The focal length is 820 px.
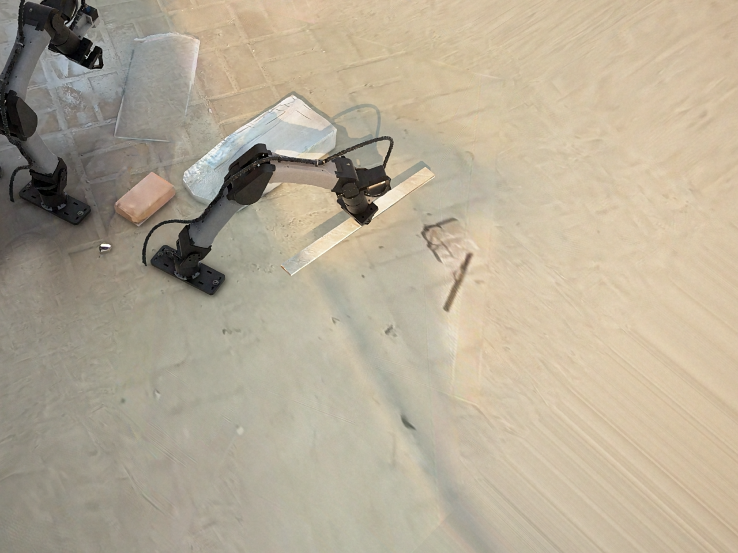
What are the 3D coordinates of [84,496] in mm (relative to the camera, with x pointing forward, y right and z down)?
(1865, -644, 499)

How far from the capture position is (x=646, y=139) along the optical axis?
2665mm

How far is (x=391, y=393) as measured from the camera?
6.822 ft

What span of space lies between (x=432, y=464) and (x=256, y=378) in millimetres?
485

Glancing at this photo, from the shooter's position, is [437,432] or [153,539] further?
[437,432]

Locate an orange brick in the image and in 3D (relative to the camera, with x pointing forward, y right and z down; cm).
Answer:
(147, 189), at (229.6, -61.6, -24.2)

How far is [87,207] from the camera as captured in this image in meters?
2.285

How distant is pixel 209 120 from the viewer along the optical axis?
2.535 meters

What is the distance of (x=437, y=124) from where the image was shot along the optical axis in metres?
2.612

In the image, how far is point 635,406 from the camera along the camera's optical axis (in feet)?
6.978

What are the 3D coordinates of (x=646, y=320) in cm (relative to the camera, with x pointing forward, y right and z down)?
(227.7, 76.6, 12.2)

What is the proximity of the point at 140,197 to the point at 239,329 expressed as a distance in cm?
48.5

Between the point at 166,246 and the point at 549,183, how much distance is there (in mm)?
1154

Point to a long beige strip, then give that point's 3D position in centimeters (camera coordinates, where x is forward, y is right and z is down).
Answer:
[335, 235], at (222.5, -9.1, -11.0)

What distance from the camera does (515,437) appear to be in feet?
6.715

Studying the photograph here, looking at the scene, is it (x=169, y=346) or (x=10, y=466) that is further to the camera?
(x=169, y=346)

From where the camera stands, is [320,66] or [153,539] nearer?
[153,539]

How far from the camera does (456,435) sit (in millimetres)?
2035

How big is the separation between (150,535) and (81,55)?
3.934 feet
